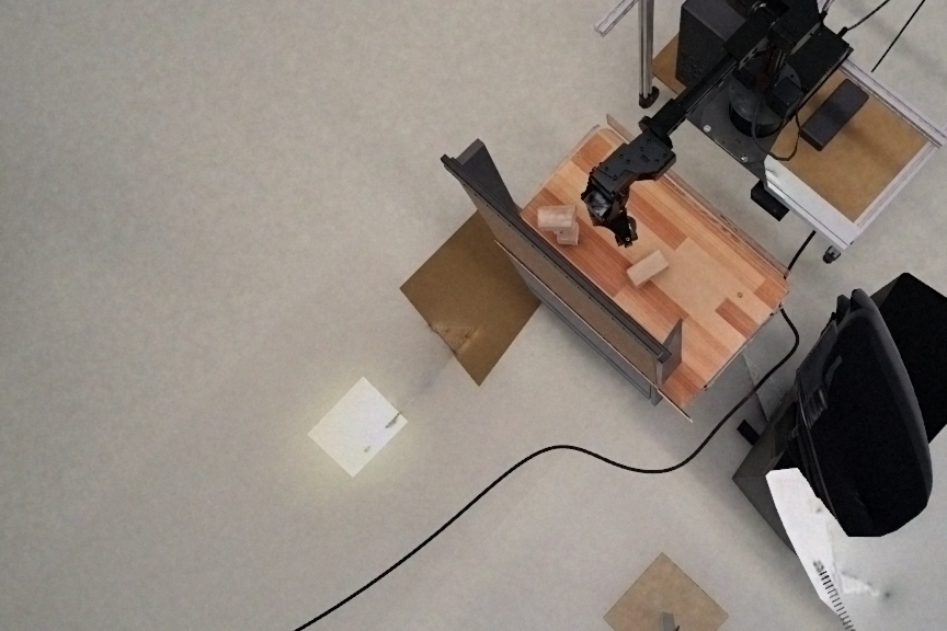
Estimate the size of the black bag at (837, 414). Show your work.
True span ≈ 30.5 cm
Opposite edges: (811, 348), (885, 534)
Apparent span = √((885 - 811)² + (534 - 348)²) = 200 px
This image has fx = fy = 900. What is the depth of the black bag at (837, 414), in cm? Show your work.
Distance = focal length × true span / apparent span = 900 × 30.5 / 200 = 137.2 cm
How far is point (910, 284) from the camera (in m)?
1.411
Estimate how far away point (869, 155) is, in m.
1.767
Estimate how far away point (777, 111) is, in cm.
128.8
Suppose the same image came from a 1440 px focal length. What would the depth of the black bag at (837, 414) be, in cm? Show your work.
Distance = focal length × true span / apparent span = 1440 × 30.5 / 200 = 219.6 cm
